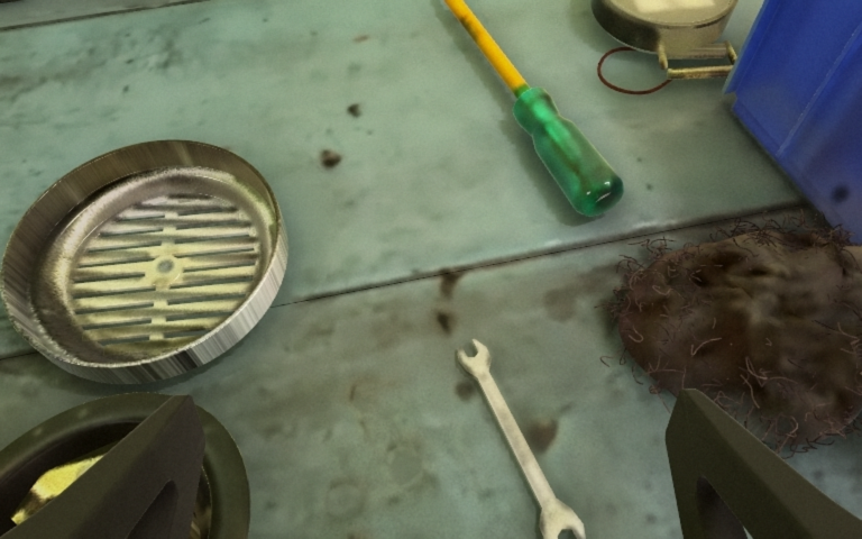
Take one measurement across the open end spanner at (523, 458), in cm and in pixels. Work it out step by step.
Physical size ≈ 8.1 cm
Opposite edges: (460, 344), (562, 529)
Apparent size = sqrt((562 - 460)^2 + (529 - 344)^2) = 211 px
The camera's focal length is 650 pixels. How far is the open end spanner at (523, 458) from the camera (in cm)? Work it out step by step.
Depth = focal length * physical size / apparent size = 650 * 8.1 / 211 = 25.0 cm
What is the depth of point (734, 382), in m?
0.247
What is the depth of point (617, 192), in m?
0.297
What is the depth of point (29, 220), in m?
0.287
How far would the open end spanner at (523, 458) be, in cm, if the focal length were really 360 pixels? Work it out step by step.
Depth = focal length * physical size / apparent size = 360 * 8.1 / 211 = 13.8 cm
